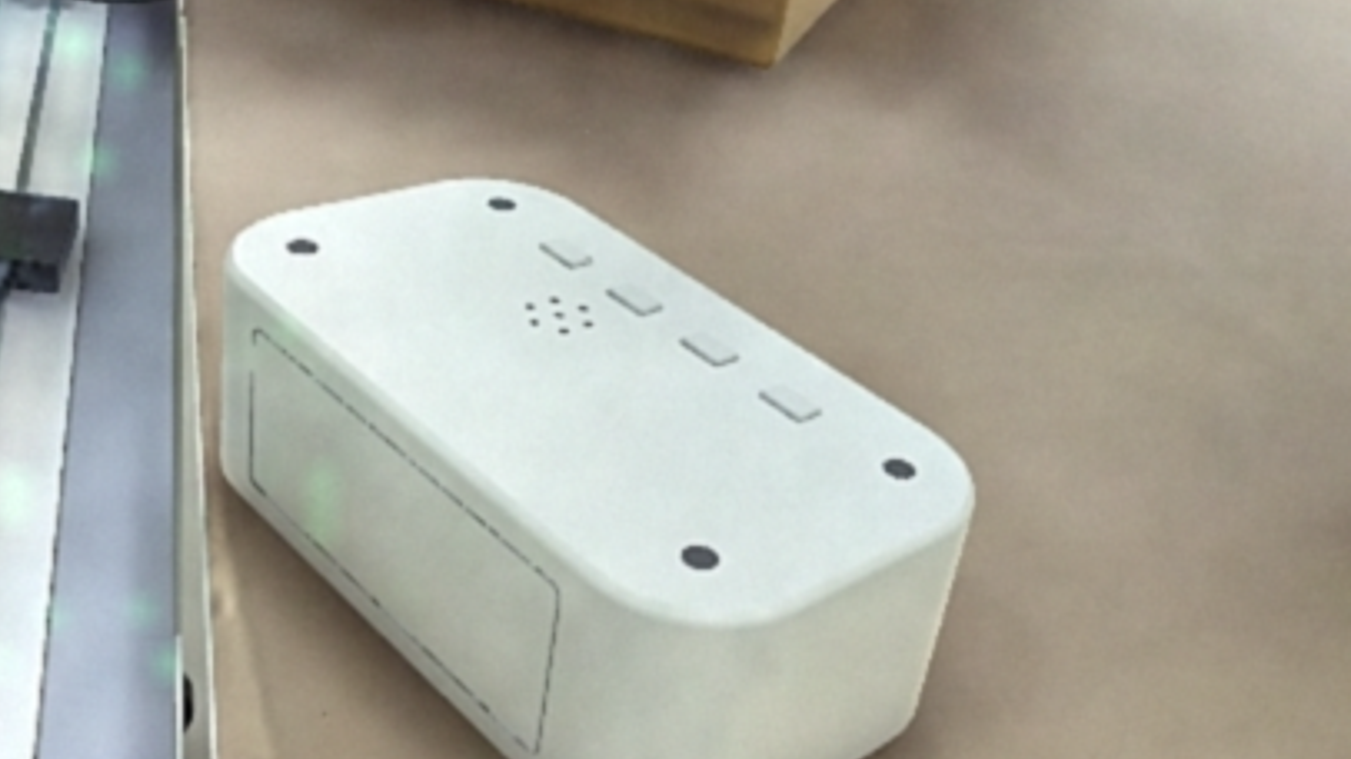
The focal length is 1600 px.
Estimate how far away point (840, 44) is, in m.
0.592
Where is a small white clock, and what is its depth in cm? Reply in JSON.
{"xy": [803, 530], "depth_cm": 23.7}
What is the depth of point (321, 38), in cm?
50.5
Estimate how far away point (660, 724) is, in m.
0.225
